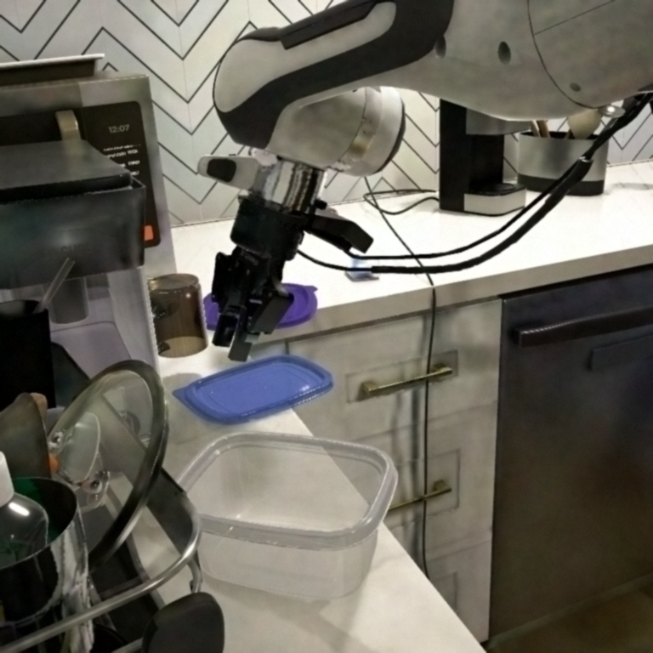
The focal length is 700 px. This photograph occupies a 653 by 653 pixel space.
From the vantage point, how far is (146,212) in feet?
3.590

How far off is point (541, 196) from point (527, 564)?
984 millimetres

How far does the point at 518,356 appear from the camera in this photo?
1.215 meters

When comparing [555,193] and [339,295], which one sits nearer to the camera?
[555,193]

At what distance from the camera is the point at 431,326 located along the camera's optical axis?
109.8 centimetres

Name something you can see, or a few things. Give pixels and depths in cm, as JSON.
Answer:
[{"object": "blue lid", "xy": [273, 375], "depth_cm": 81.3}, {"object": "clear container", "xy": [310, 514], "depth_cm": 55.5}]

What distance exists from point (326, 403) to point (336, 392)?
2.3 cm

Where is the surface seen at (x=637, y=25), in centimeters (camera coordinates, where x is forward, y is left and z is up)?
(37.9, -16.8, 16.3)

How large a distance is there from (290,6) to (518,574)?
1.263 m

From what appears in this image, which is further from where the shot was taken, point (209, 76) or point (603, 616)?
point (603, 616)

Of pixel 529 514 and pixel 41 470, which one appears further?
pixel 529 514

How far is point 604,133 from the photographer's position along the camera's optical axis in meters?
0.550

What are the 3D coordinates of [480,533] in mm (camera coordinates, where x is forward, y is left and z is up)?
(1324, -292, -392)

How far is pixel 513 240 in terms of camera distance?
2.282ft

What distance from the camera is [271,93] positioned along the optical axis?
1.816 ft

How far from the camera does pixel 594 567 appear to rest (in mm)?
1496

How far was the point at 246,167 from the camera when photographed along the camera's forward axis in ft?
2.350

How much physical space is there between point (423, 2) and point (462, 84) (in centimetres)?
5.7
